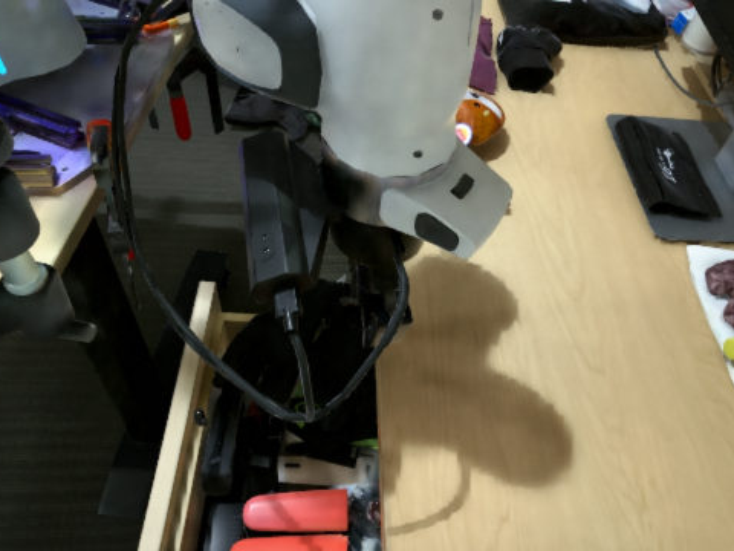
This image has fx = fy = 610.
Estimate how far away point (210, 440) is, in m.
0.66
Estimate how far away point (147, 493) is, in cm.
112.9
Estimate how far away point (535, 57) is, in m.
0.90
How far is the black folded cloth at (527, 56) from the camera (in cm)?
98.5
